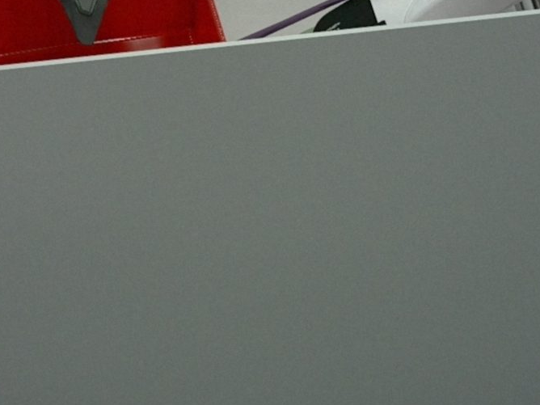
the point at (343, 118) camera distance = 208 centimeters
the point at (143, 194) camera distance = 210 centimeters
the point at (33, 263) camera distance = 213 centimeters
